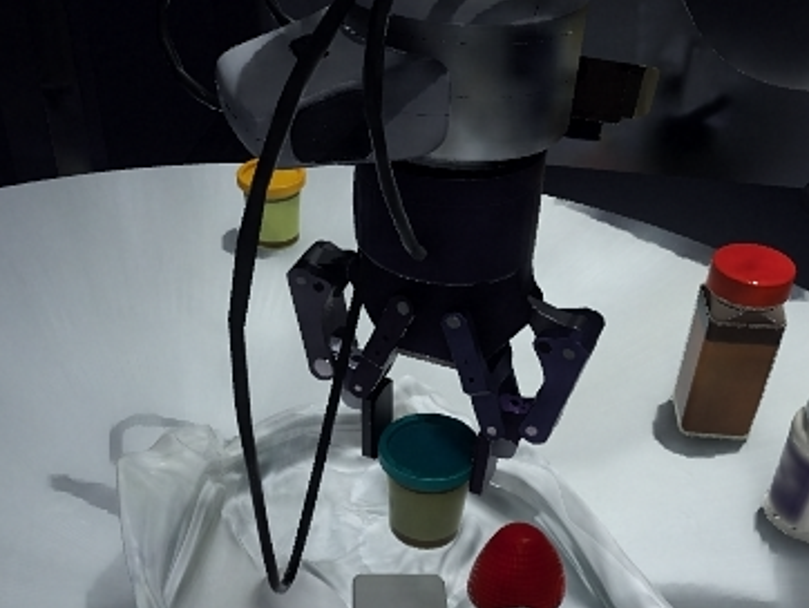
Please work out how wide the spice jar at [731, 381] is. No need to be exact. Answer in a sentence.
That'd be about 0.05 metres.
